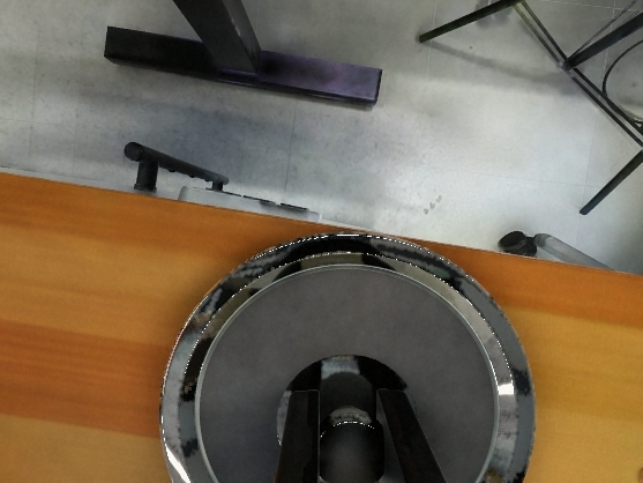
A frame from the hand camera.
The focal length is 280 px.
Of the spot at (110, 291) and the spot at (149, 114), the one in front from the camera's view is the spot at (110, 291).
Of the spot at (522, 284) and the spot at (291, 424), the one in front from the camera's view is the spot at (291, 424).
Of the spot at (238, 362) and the spot at (126, 98), the one in front from the camera's view is the spot at (238, 362).
The distance from the spot at (110, 291) to the spot at (126, 98) is 75.9 cm.
The Euclidean distance from the spot at (238, 362) to the spot at (149, 114) measures 75.7 cm.
The range from the camera to the spot at (67, 340) is 9.1 cm.
